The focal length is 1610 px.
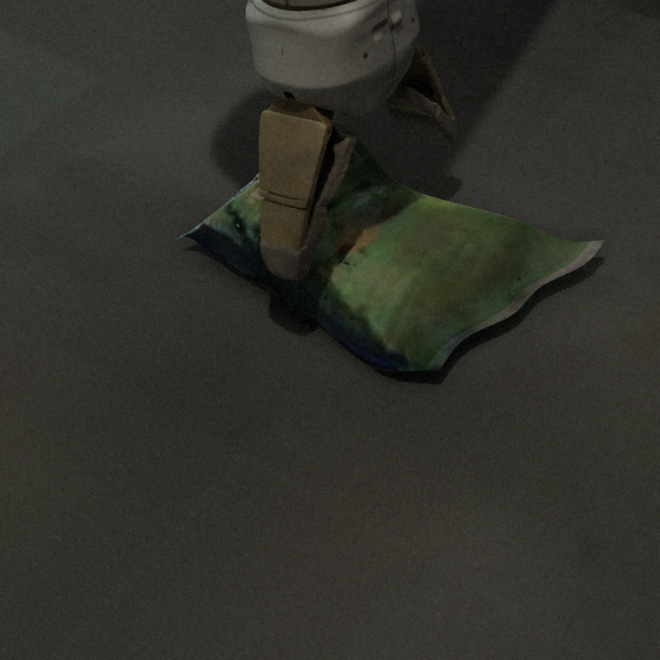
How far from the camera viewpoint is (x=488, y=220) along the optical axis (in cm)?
97.7

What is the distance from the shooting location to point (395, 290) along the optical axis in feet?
3.06

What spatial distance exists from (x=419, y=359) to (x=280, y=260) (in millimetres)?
98

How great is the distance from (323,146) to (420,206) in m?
0.12

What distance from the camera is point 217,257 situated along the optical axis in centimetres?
98.7

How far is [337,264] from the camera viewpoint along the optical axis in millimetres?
941

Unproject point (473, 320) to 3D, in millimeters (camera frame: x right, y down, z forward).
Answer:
(83, -5, 940)

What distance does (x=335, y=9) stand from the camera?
0.84 metres

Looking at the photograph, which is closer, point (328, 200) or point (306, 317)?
point (328, 200)

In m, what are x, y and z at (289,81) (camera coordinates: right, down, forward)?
(-0.022, -0.134, 0.867)

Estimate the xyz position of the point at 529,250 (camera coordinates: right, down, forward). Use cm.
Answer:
(12.1, -4.8, 97.2)

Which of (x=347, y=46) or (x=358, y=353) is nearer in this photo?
(x=347, y=46)

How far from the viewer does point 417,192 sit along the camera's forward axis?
3.254ft

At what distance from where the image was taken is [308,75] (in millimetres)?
859

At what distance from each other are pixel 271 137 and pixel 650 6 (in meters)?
1.84

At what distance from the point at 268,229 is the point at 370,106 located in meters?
0.09

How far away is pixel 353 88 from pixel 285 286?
0.14 meters

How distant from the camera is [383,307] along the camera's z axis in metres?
0.93

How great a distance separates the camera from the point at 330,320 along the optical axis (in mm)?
938

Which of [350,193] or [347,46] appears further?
[350,193]

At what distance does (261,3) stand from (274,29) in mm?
17
